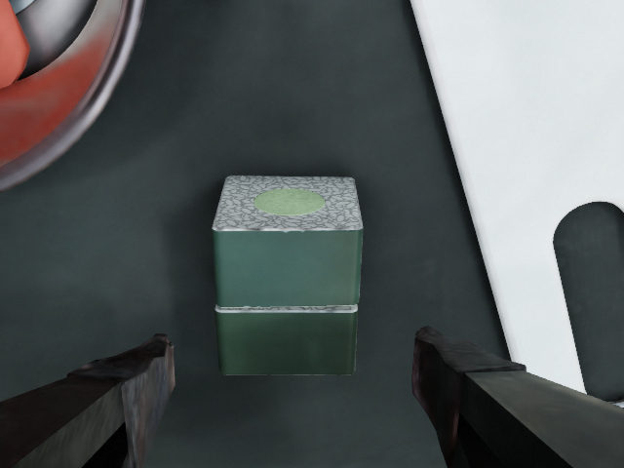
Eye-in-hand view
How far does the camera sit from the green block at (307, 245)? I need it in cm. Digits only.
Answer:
15.6
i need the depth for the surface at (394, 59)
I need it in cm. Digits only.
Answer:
17.4
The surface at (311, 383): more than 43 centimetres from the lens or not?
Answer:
no
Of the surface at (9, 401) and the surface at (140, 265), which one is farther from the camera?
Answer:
surface at (140, 265)
